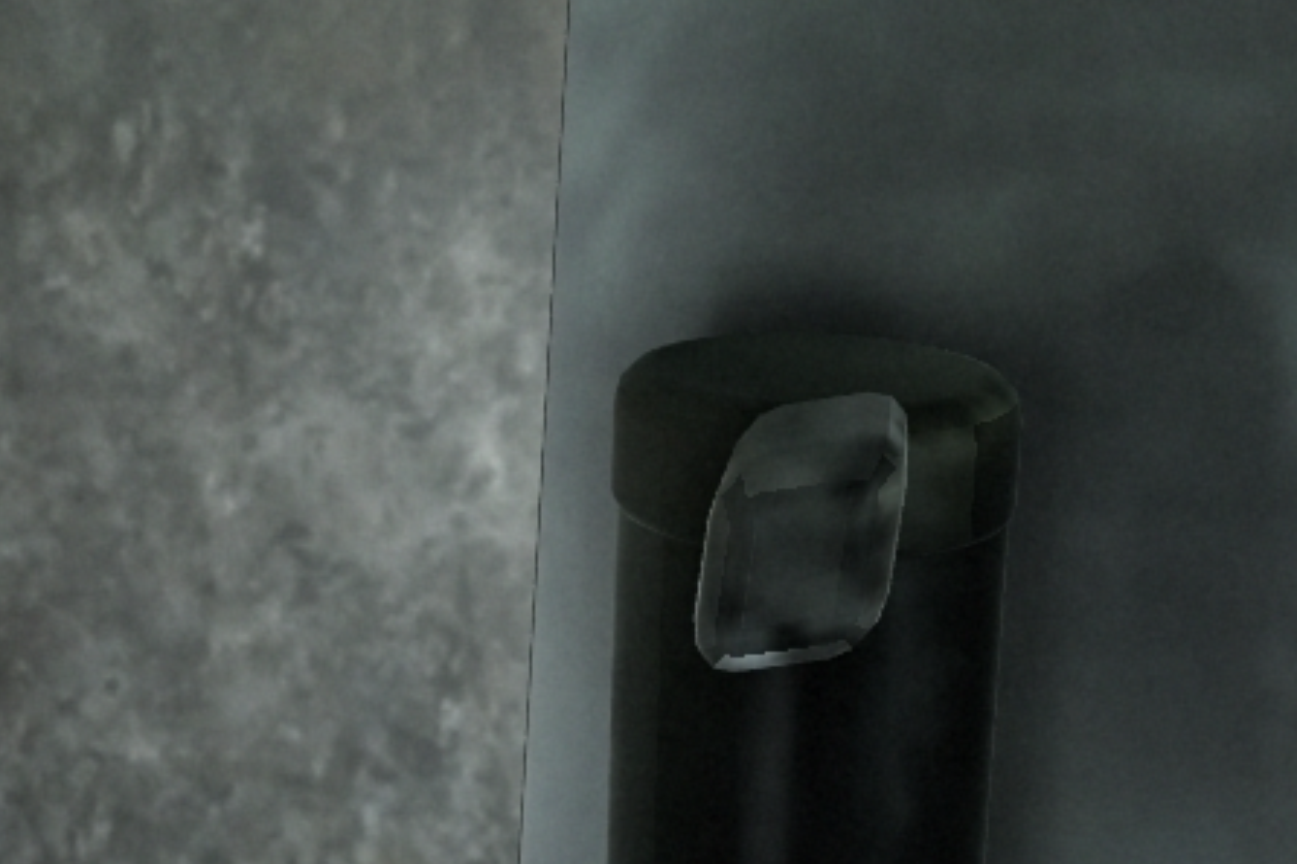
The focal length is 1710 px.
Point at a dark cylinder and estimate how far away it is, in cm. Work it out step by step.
Location: (833, 720)
Edges: (613, 641), (999, 646)
Apparent span = √((999 - 613)² + (646 - 641)²) = 386 px
Actual span ≈ 3.7 cm
Depth = focal length · actual span / apparent span = 1710 · 3.7 / 386 = 16.4 cm
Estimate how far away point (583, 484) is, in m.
0.19
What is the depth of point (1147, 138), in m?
0.19
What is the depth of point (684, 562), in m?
0.16
